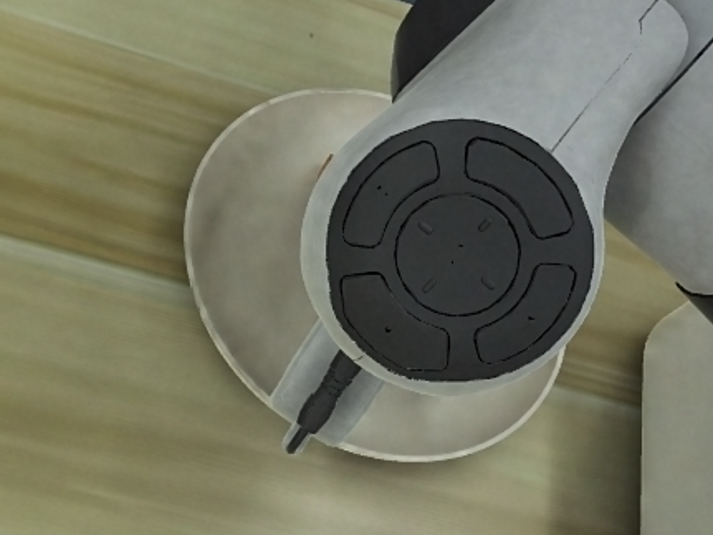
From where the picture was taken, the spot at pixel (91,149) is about 65 cm away.
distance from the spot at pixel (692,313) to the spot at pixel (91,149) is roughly 33 cm
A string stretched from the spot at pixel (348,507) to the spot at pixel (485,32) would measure 33 cm.
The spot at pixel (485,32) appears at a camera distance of 35 cm.
